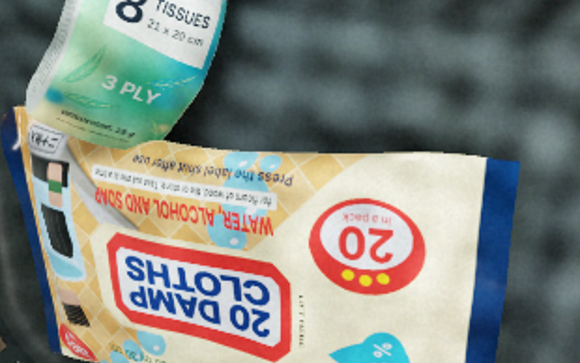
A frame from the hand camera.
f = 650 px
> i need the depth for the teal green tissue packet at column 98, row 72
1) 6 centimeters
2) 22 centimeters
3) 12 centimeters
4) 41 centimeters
2)
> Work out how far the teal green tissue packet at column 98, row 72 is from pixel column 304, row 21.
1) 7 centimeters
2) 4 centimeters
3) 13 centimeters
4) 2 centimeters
1)
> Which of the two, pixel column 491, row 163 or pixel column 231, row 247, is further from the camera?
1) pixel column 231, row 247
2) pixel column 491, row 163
1)
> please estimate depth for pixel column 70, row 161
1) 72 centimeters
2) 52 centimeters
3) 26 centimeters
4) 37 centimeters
3)
